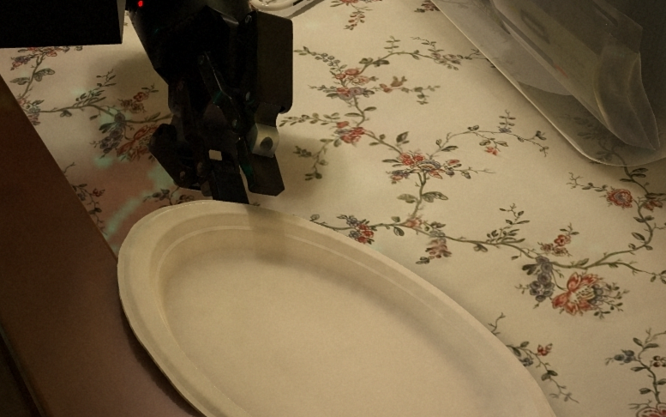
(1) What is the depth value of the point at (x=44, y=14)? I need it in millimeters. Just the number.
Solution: 202
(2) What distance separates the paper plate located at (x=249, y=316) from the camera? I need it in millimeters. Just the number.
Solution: 638
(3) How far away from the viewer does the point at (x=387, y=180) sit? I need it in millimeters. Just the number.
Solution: 838
